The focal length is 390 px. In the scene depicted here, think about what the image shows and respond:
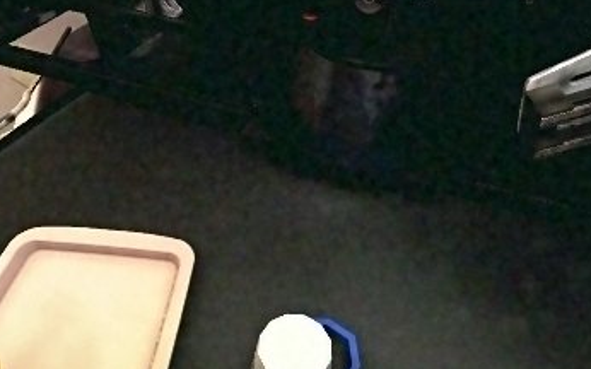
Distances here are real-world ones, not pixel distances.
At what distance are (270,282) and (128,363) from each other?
0.114 metres

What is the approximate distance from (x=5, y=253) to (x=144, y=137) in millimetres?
177

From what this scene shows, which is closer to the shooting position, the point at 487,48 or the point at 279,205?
the point at 279,205

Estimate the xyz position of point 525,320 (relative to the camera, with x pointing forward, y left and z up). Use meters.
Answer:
(0.288, -0.168, -0.103)

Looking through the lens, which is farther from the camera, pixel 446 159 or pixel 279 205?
pixel 446 159

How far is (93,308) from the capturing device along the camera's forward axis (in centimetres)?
26.3

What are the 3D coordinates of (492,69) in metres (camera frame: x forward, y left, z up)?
(0.524, -0.239, 0.135)

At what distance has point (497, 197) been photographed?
0.385 m

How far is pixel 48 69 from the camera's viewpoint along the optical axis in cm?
48.4

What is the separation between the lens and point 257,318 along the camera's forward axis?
0.888 feet

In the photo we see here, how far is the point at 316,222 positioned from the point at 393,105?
0.124m

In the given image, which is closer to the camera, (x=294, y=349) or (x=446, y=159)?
(x=294, y=349)

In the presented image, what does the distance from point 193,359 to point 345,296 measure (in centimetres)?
12.0

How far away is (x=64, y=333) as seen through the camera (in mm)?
247

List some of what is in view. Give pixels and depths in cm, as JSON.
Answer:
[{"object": "pail", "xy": [298, 339], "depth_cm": 21.4}]

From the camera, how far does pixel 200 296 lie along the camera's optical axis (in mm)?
280

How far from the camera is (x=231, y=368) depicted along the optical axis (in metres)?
0.243

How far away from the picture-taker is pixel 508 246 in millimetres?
338
